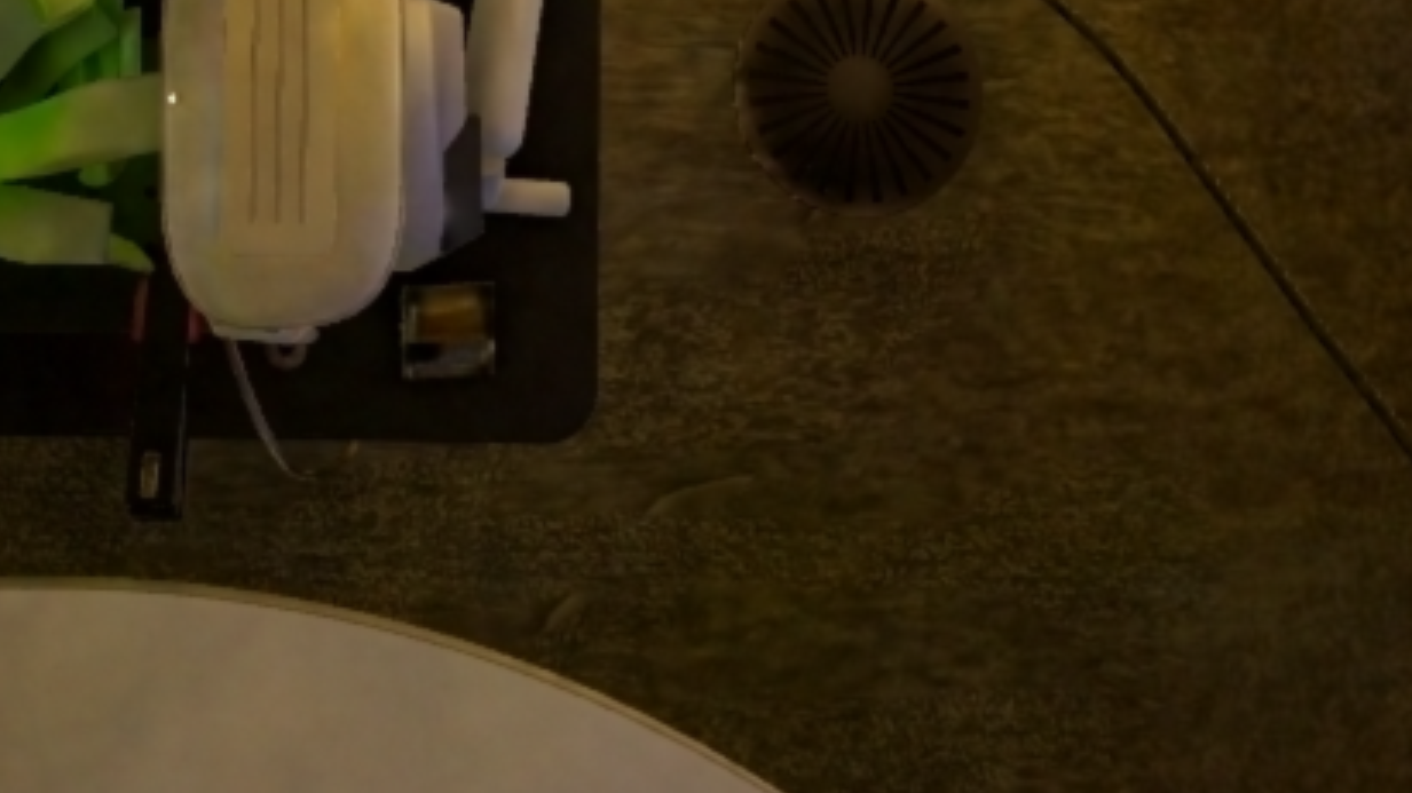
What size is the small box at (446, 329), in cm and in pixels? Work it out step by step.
Actual span ~ 4.4 cm
Edges: (446, 284), (446, 377)
Apparent span = 377 - 284 = 93 px
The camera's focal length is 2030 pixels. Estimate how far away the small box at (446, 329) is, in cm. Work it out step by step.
Distance = focal length * actual span / apparent span = 2030 * 4.4 / 93 = 96.0 cm
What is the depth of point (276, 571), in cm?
164.9
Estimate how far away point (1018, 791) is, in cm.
170.2
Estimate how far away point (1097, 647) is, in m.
1.73
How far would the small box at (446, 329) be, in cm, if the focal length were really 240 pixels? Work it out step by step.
Distance = focal length * actual span / apparent span = 240 * 4.4 / 93 = 11.4 cm
